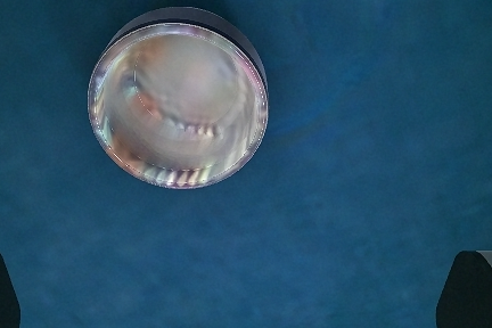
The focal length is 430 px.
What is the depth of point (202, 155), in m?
0.17
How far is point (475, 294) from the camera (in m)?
0.07
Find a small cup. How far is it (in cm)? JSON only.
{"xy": [194, 89], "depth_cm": 17.5}
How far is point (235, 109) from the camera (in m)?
0.18
